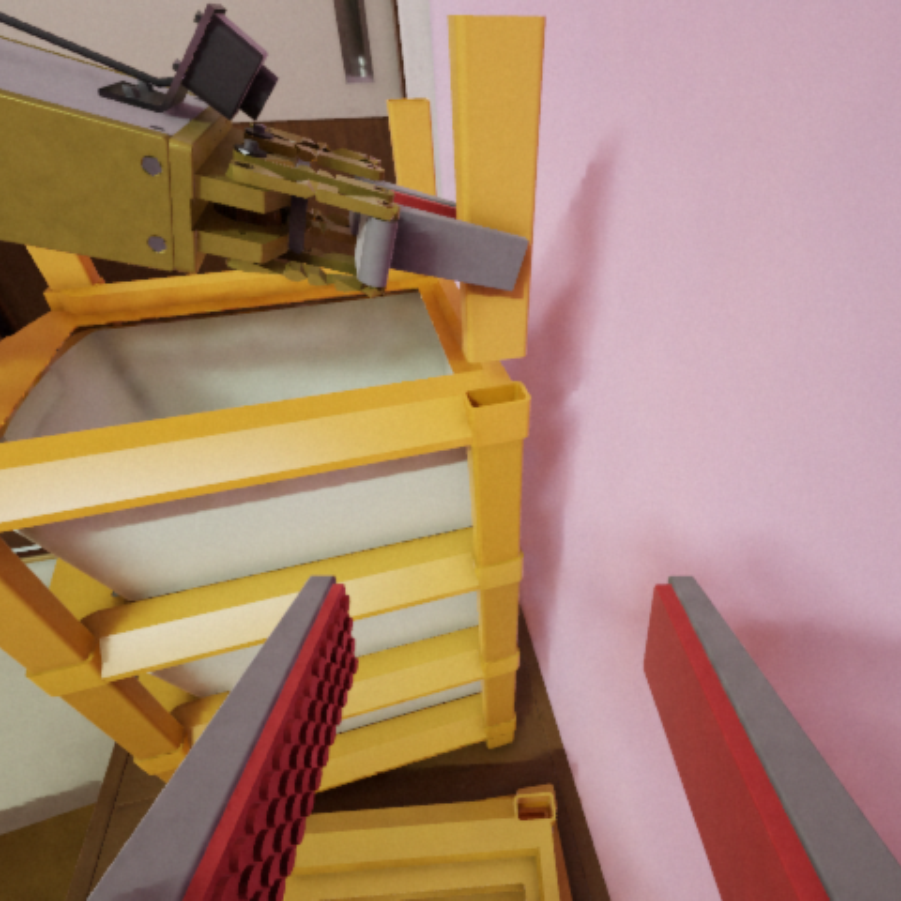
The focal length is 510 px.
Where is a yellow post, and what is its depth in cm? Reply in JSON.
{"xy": [479, 76], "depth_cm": 18.7}
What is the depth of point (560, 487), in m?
0.458
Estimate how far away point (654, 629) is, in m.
0.098
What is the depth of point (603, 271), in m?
0.301
